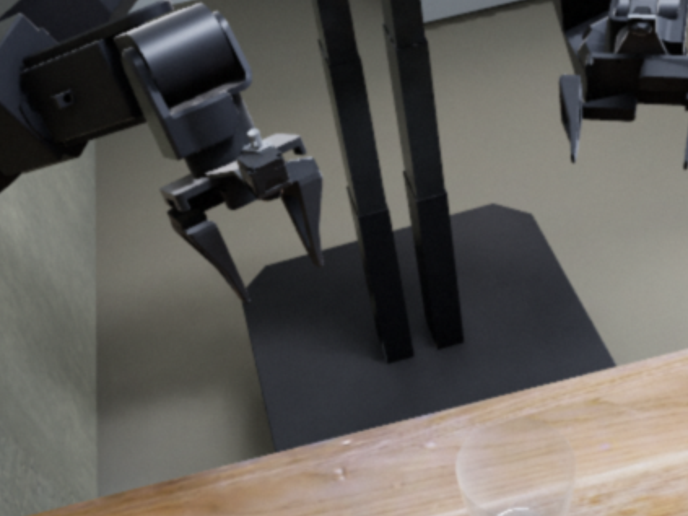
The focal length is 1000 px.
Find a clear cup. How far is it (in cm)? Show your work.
Pixel: (513, 466)
Opposite edges: (470, 515), (575, 462)
Apparent span = √((575 - 470)² + (515 - 462)²) = 118 px
Actual span ≈ 9.0 cm
Depth = focal length · actual span / apparent span = 1000 · 9.0 / 118 = 76.3 cm
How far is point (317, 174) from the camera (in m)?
0.73
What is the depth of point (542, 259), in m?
1.92
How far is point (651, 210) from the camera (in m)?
2.33
